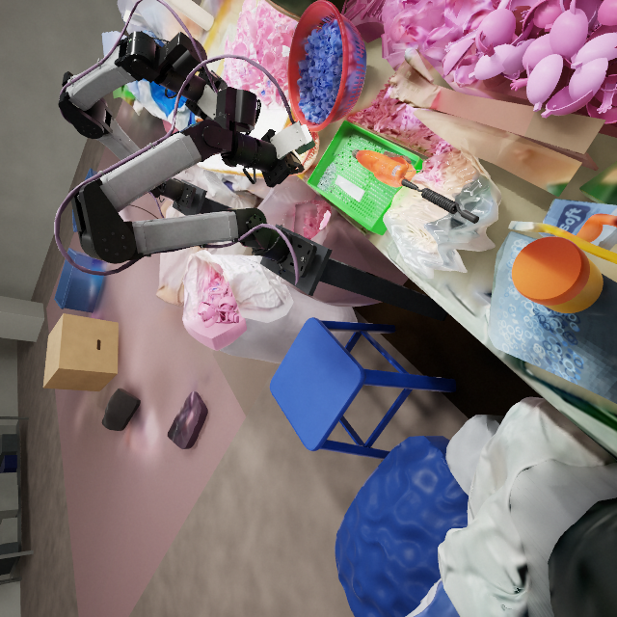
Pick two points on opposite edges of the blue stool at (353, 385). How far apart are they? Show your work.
Physical size ≈ 36.2 cm
Endpoints: (302, 442), (385, 351)
Size in the image = sqrt((385 - 302)^2 + (442 - 351)^2) = 123 px
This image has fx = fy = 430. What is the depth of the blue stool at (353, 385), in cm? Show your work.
Depth = focal length * physical size / size in the image = 430 * 36.2 / 123 = 126.6 cm
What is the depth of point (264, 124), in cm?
110.7
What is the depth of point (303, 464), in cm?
168.5
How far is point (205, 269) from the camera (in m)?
1.413
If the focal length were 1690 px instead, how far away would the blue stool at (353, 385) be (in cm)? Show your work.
Depth = focal length * physical size / size in the image = 1690 * 36.2 / 123 = 497.4 cm
